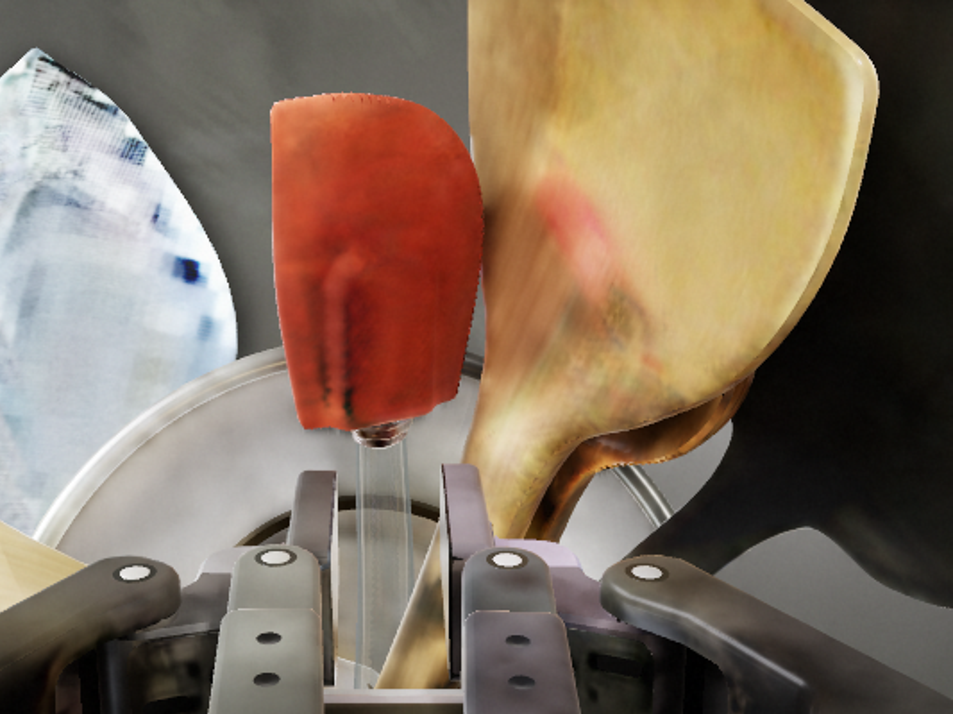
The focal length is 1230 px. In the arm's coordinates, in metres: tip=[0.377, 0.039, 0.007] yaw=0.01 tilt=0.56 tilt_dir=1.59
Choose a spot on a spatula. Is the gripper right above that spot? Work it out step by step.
Spatula: at (401, 167)
Spot straight below the gripper: (389, 564)
Offset right in the image ≈ 0.003 m
Offset up in the image ≈ 0.057 m
Image right, in the arm's axes = (cos(yaw), sin(yaw)) = (cos(0.01), sin(0.01)) = (1.000, 0.010)
Image up, in the arm's axes = (-sin(yaw), cos(yaw)) = (-0.010, 1.000)
Move = offset right * image right + offset up * image up = 0.003 * (1.000, 0.010) + 0.057 * (-0.010, 1.000) = (0.002, 0.057) m
Target = tip + move = (0.377, 0.039) + (0.002, 0.057) = (0.379, 0.096) m
Distance to move = sqrt(0.002^2 + 0.057^2) = 0.057 m
Lined up (within 0.02 m)? 0.057 >= 0.02, so no
